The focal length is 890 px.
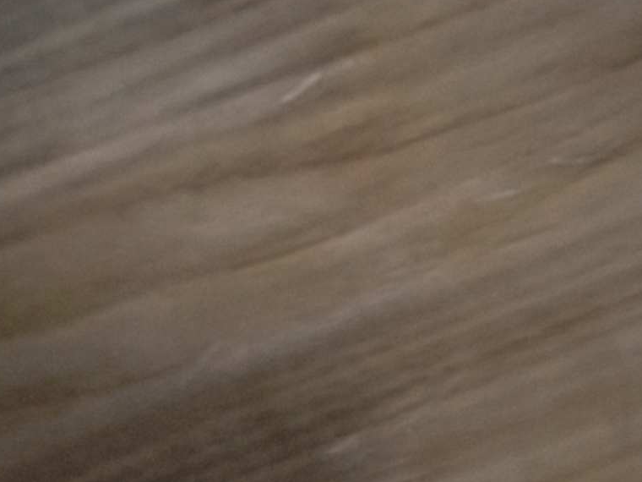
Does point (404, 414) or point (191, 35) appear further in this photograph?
point (404, 414)

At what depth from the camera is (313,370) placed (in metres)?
0.18

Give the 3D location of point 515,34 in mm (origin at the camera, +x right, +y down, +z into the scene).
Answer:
(35, -38, 164)

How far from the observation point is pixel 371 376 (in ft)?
0.60

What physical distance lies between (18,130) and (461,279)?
0.297ft

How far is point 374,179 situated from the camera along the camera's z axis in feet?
0.56

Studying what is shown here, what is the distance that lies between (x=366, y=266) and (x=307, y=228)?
1.4cm

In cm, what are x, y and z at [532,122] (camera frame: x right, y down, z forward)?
(4.0, -2.2, 16.9)

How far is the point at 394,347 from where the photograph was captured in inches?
7.18

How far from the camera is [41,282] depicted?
0.18 metres

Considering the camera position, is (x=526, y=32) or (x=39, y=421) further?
(x=39, y=421)

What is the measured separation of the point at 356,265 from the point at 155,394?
0.05 meters

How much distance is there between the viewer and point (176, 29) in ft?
0.53

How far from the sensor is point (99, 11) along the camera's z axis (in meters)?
0.16

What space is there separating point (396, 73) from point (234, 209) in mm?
40

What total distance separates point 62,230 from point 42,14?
41 mm

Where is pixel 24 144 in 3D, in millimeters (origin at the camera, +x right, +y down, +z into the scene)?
(-56, -18, 168)

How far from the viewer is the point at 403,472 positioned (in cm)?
19.1

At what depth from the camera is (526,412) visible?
0.19 meters

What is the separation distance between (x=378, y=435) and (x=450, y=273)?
39mm
